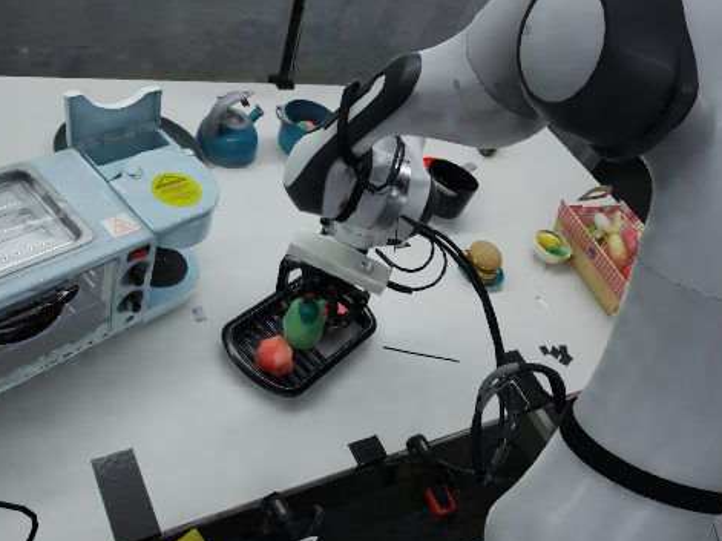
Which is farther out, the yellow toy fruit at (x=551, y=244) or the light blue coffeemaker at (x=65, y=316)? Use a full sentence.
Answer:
In terms of distance to the camera, between the yellow toy fruit at (x=551, y=244) and the light blue coffeemaker at (x=65, y=316) the larger belongs to the yellow toy fruit.
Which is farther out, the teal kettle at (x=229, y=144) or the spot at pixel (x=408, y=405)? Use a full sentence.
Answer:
In terms of distance to the camera, between the teal kettle at (x=229, y=144) and the spot at pixel (x=408, y=405) the larger belongs to the teal kettle at (x=229, y=144).
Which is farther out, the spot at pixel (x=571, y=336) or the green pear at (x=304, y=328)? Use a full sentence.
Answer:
In terms of distance to the camera, between the spot at pixel (x=571, y=336) and the green pear at (x=304, y=328) the larger belongs to the spot at pixel (x=571, y=336).
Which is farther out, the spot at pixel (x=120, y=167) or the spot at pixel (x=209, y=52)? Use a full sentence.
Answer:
In terms of distance to the camera, between the spot at pixel (x=120, y=167) and the spot at pixel (x=209, y=52) the larger belongs to the spot at pixel (x=209, y=52).
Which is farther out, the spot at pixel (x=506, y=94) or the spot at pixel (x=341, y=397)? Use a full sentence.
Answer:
In terms of distance to the camera, between the spot at pixel (x=506, y=94) and the spot at pixel (x=341, y=397) the larger belongs to the spot at pixel (x=341, y=397).
